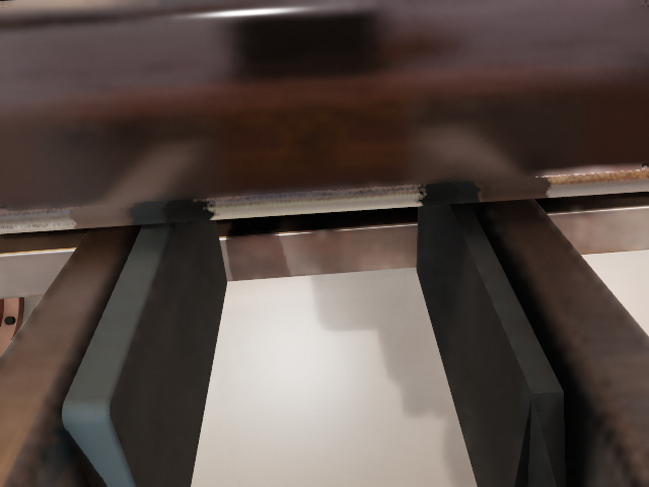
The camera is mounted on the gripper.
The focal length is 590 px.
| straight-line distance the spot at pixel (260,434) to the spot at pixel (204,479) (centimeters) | 8.2 |
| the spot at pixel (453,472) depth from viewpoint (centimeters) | 68.5 |
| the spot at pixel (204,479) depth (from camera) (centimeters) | 68.8 |
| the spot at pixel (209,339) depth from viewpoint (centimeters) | 6.9 |
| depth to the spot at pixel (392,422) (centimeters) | 69.1 |
